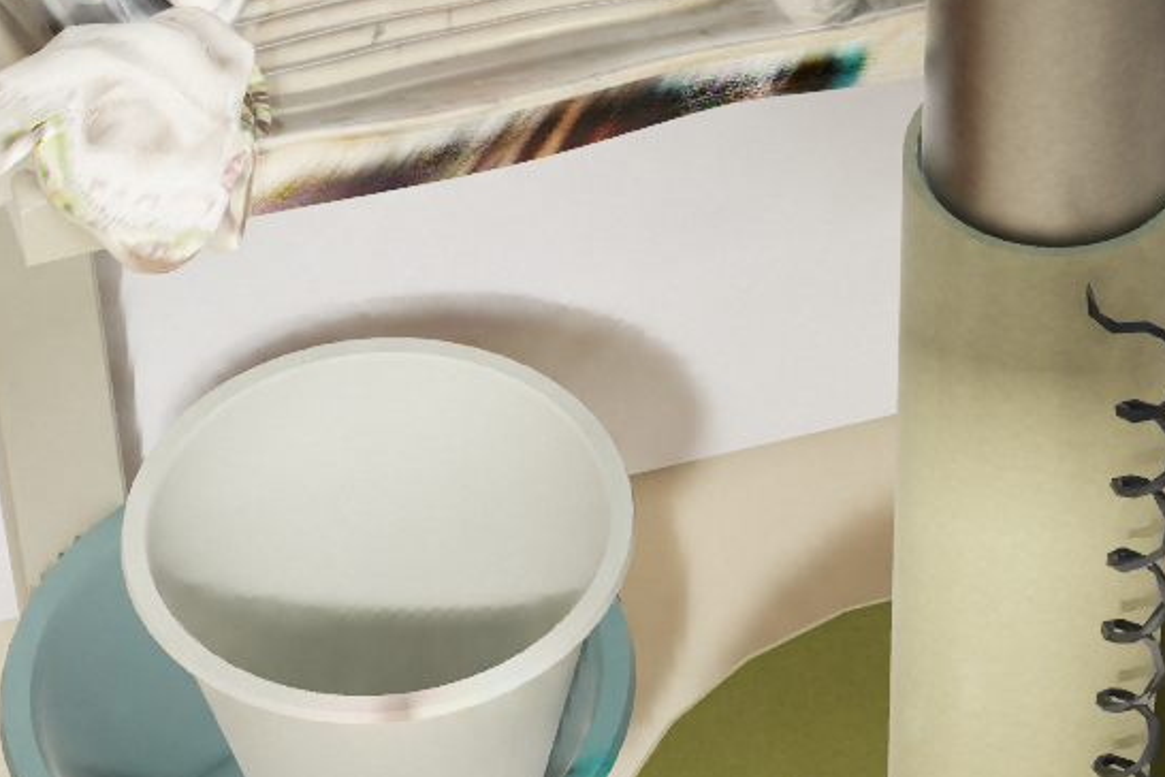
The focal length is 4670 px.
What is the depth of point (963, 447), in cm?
252.9
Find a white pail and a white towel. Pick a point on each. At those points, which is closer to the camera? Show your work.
White pail: at (361, 521), depth ≈ 326.6 cm
White towel: at (129, 129), depth ≈ 250.8 cm
Compare the depths: 250.8 < 326.6
Closer to the camera: white towel
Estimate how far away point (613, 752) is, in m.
3.102
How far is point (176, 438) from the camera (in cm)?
313.8
